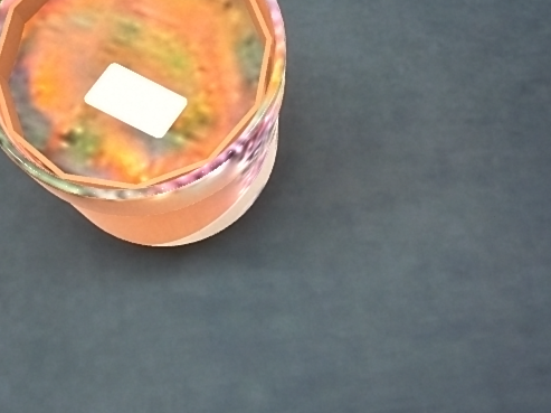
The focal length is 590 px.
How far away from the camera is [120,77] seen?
0.506 feet

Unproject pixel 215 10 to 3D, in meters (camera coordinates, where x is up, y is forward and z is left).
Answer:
(0.057, 0.172, 0.018)

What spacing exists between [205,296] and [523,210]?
0.117m

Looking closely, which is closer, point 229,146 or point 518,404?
point 229,146

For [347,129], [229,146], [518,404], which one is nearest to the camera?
[229,146]

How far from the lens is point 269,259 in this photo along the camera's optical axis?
0.209 m

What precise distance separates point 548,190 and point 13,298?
0.195m

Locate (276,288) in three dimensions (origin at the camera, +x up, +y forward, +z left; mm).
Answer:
(-29, 206, 0)

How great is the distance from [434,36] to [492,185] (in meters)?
0.063

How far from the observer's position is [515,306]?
20.6cm

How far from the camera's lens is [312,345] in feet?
0.659

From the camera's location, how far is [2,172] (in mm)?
217

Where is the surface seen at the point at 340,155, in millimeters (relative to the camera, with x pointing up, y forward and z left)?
(19, 220, -24)

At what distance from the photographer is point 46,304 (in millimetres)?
203

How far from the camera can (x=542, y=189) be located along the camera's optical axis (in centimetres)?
21.7

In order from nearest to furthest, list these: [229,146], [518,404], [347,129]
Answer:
[229,146]
[518,404]
[347,129]

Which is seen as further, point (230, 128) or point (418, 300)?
point (418, 300)

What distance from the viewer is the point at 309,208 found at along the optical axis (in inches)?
8.44

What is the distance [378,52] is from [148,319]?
13.3cm

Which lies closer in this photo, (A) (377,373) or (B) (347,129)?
(A) (377,373)

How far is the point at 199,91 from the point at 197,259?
0.068m

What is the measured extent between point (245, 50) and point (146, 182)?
0.162ft

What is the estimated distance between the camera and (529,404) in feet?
0.645
